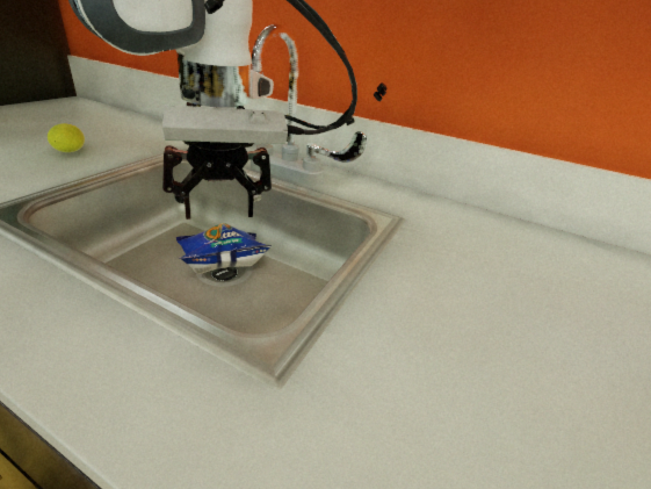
Question: How far from the snack packet at (x=216, y=256) is the faucet handle at (x=359, y=138)? Give it in mm. Leave out the unit.
Answer: 284

Question: Would you say point (x=491, y=19) sits under 1000 mm away from the camera?
Answer: Yes

Question: Which of the faucet spout at (x=270, y=31) and the yellow lemon at (x=72, y=137) is at the front, depth-wise?
Answer: faucet spout

Question: Looking at this photo, what's the depth of point (x=167, y=261)? Give it in mm. Leave out the unit.
Answer: 596

Question: Could you check which is nearer to the camera, the snack packet at (x=216, y=256) or point (x=80, y=414)?
Answer: point (x=80, y=414)

Question: Which would the camera see as farther away: the faucet handle at (x=359, y=138) or point (x=359, y=436)?
Answer: faucet handle at (x=359, y=138)

Question: Compute the depth of point (x=276, y=169) in camera coordinates. Give it in mm. Leave out the unit.
Answer: 657

Question: Is point (x=555, y=116) more than 1000 mm from where the picture was taken?
Answer: No

